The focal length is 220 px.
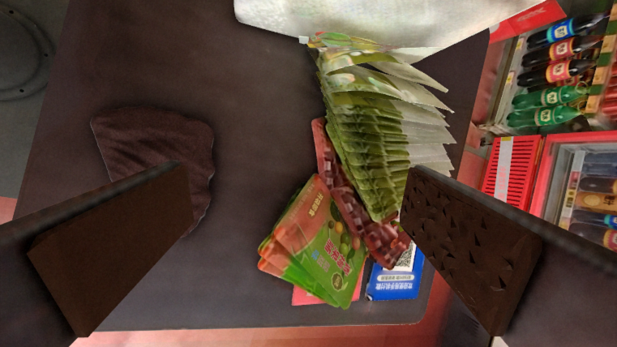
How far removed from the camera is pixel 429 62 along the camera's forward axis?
37.7 centimetres

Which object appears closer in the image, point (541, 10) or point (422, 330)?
point (541, 10)

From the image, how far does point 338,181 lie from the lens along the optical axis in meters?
0.306

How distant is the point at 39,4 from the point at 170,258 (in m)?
0.639

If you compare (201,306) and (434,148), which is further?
(434,148)

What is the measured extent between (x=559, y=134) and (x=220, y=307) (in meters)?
1.768

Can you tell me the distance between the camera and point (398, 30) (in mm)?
256

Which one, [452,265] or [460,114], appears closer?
[452,265]

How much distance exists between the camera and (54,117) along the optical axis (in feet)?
0.701

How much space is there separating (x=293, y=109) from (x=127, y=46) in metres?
0.192

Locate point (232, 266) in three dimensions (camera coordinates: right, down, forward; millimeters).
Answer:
(-102, 124, 286)

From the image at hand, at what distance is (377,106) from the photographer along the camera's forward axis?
267 millimetres

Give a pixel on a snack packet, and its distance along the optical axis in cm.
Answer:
(337, 45), 24.3 cm

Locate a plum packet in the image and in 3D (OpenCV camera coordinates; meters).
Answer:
(306, 224), at (-0.003, 0.060, 0.255)

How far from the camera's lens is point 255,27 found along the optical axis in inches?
10.75

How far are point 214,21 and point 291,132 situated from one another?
0.521 feet

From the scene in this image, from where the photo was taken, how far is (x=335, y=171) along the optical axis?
0.307 metres

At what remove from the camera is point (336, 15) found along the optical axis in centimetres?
23.9

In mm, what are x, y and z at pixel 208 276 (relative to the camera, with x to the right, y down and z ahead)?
(-129, 133, 277)
